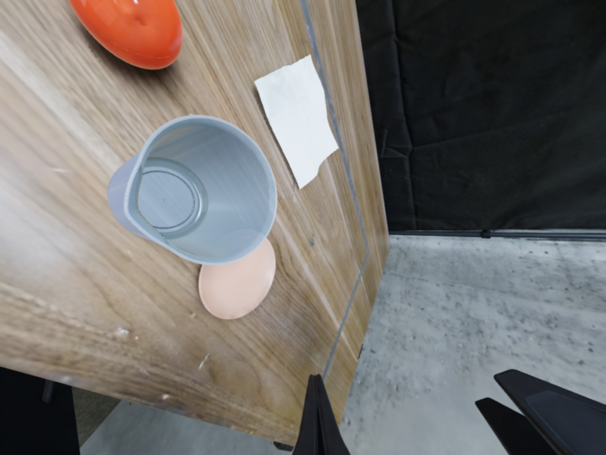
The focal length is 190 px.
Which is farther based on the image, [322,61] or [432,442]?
[432,442]

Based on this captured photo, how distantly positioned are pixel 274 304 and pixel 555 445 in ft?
0.806

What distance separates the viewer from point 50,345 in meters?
0.115

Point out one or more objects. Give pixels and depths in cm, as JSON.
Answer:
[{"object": "translucent blue measuring cup", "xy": [212, 166], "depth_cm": 14.8}, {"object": "white napkin", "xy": [292, 92], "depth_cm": 26.6}]

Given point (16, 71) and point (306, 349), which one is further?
point (306, 349)

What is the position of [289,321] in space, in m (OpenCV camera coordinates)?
(-0.023, 0.152, 0.303)

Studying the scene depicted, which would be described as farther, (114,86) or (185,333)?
(185,333)

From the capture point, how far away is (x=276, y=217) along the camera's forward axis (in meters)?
0.268

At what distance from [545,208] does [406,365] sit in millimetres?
632

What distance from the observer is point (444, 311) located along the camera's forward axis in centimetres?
61.5

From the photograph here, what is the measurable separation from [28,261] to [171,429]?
91.0 centimetres

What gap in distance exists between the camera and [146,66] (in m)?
0.125

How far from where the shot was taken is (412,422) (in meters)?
0.462

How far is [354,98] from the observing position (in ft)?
1.533

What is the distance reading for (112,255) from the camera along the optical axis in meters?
0.135

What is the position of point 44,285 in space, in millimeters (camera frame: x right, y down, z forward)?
(-155, 35, 112)

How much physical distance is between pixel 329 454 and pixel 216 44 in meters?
0.301

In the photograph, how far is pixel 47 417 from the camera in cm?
28.7
